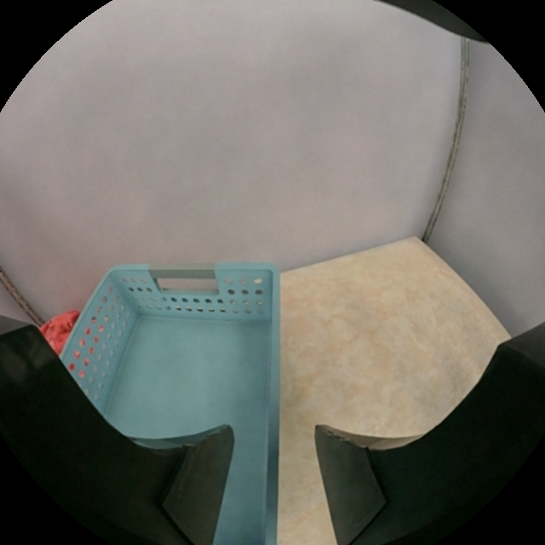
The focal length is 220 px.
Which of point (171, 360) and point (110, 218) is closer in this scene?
point (171, 360)

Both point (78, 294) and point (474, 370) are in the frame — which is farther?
point (78, 294)

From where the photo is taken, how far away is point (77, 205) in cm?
25.3

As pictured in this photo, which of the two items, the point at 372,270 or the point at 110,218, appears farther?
the point at 372,270

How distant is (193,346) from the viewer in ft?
0.77

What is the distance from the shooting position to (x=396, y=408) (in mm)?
261

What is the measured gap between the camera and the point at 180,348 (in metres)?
0.23

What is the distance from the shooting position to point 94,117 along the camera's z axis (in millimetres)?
183

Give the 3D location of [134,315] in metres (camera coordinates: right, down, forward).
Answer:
(-0.188, 0.059, 0.253)

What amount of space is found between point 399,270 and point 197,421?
1.764 ft

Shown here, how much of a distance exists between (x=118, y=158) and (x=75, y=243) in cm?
18.9

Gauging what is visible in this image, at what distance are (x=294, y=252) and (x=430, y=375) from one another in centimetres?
38.9

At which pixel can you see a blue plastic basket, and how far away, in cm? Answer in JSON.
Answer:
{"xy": [167, 354], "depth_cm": 22.4}

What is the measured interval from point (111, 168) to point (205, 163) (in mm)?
157

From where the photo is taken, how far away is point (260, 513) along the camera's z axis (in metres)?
0.10

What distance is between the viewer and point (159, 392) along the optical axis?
0.617ft

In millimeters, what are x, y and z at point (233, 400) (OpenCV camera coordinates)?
(-39, 127, 189)

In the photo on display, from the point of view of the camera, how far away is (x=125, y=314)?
233 mm
